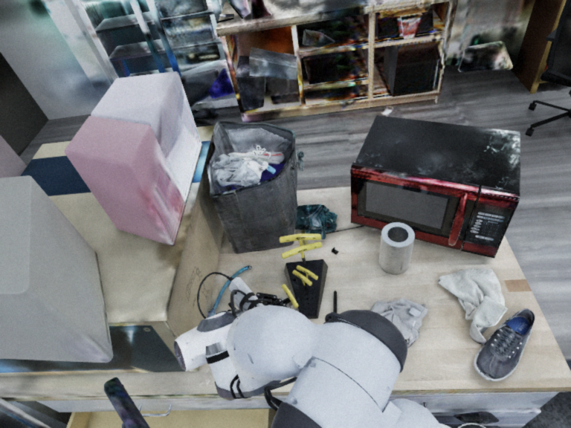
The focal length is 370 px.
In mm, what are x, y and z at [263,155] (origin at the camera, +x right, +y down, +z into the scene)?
(-84, -224, 1421)

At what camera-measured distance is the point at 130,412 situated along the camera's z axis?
0.76 meters

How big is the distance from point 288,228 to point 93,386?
2.568 feet

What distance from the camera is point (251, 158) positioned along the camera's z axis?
1.39 m

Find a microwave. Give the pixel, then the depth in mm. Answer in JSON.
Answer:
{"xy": [444, 160], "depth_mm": 1159}

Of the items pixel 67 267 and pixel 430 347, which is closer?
pixel 67 267

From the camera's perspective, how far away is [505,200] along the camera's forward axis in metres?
1.03

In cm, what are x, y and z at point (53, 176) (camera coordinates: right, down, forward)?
(-81.5, -13.2, 129.9)

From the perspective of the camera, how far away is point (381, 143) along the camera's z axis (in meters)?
1.26

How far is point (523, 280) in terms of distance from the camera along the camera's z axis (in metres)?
1.16

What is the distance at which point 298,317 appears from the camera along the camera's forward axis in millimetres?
515

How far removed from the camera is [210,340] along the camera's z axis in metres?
0.78

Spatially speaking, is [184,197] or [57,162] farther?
[57,162]

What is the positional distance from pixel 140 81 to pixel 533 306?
4.381ft

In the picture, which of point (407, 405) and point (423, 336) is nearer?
point (407, 405)

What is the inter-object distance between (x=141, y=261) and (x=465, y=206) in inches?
36.20

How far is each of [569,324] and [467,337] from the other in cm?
124.0

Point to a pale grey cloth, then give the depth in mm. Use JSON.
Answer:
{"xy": [481, 310], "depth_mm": 1031}

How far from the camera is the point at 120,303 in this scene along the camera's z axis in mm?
917
